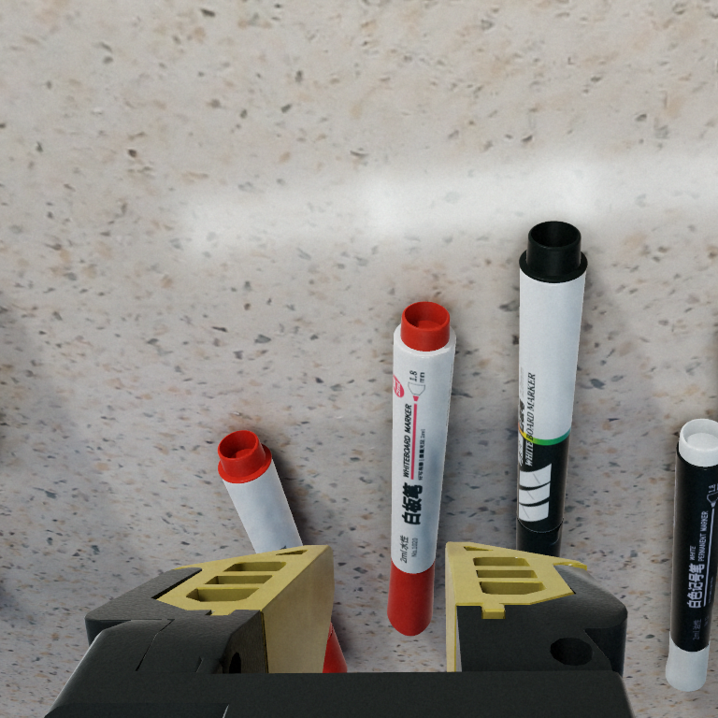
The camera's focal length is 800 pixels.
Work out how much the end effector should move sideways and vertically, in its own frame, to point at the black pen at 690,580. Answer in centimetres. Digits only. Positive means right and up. 10, -5
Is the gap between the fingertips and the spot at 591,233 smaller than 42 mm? no
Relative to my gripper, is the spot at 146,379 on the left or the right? left
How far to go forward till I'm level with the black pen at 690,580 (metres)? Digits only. 0.08
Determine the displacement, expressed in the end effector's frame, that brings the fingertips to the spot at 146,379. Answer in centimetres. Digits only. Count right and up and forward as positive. -8, 2, 6
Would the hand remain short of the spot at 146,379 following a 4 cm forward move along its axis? yes
